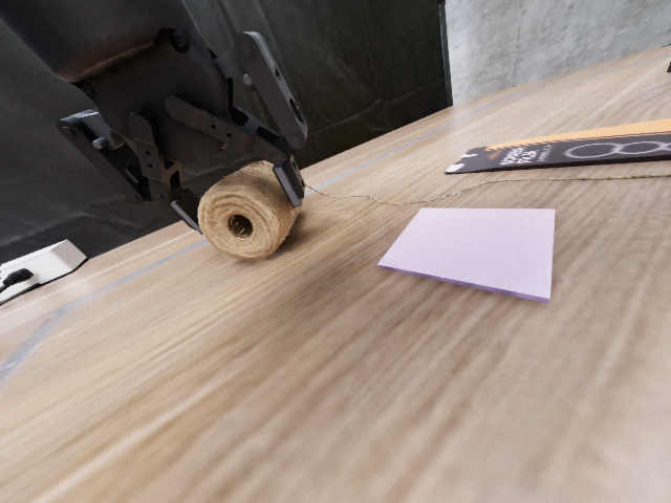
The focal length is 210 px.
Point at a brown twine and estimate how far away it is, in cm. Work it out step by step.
Position in the image: (240, 233)
Edge pixels: (222, 179), (272, 252)
Size in the image = √((272 - 222)² + (252 - 179)²) = 88 px
Real size ≈ 6.8 cm
Depth = focal length × real size / size in the image = 210 × 6.8 / 88 = 16.2 cm
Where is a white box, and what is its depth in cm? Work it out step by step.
Position in the image: (23, 268)
Edge pixels: (33, 252), (46, 284)
Size in the image = √((46 - 33)² + (284 - 252)²) = 35 px
Real size ≈ 5.5 cm
Depth = focal length × real size / size in the image = 210 × 5.5 / 35 = 33.0 cm
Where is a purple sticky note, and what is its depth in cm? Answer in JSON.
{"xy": [520, 250], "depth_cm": 10.6}
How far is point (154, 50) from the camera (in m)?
0.107
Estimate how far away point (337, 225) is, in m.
0.207
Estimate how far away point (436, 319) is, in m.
0.093
